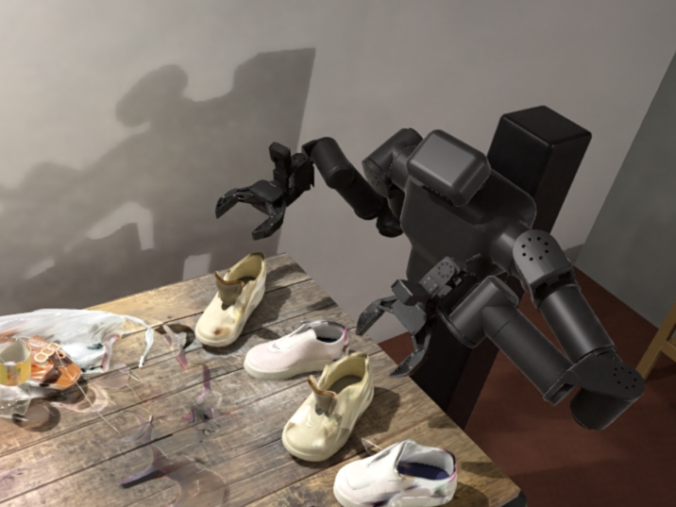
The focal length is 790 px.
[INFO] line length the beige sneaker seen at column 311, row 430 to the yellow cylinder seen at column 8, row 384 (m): 0.58
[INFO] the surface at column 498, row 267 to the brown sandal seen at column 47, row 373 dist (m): 0.95
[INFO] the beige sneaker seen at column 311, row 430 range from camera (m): 1.57
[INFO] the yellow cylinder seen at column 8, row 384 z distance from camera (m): 1.46
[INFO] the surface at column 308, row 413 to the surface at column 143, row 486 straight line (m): 0.35
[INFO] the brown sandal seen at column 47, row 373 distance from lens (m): 1.57
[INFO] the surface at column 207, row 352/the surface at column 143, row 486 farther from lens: surface at column 207, row 352
